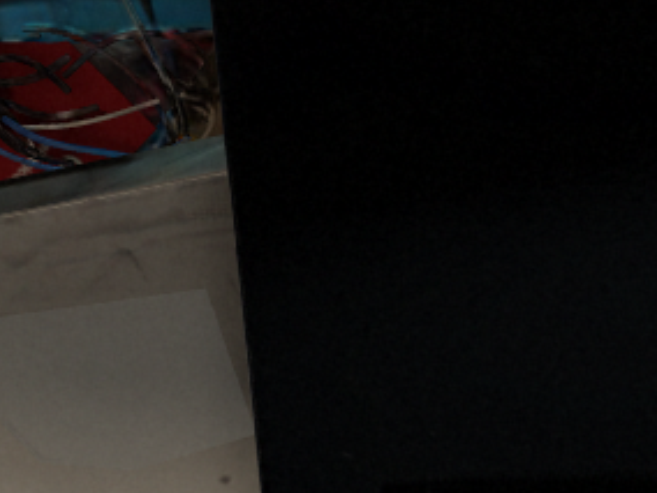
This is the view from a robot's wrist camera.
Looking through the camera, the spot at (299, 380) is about 190 mm away.
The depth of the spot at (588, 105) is 162 mm.
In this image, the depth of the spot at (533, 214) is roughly 171 mm.
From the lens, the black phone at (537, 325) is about 179 mm away.
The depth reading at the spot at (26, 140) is 894 mm.
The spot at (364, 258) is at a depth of 178 mm.
